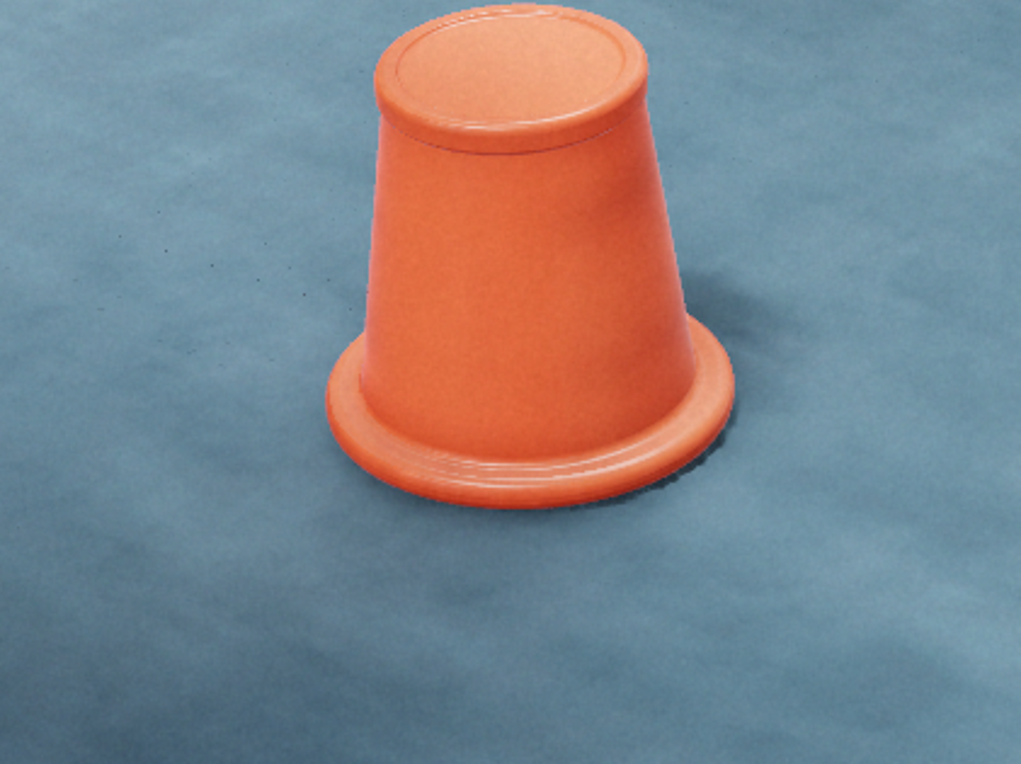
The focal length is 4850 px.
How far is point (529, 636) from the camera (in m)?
0.352
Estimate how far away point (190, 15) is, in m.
0.444
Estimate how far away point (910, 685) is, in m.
0.342
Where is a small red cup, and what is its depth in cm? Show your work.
Location: (512, 221)
Edges: (428, 21), (560, 506)
Span in pixels = sqrt((560 - 428)**2 + (506 - 21)**2) = 503 px
Physical span ~ 3.8 cm
Distance = focal length * physical span / span in pixels = 4850 * 3.8 / 503 = 36.6 cm
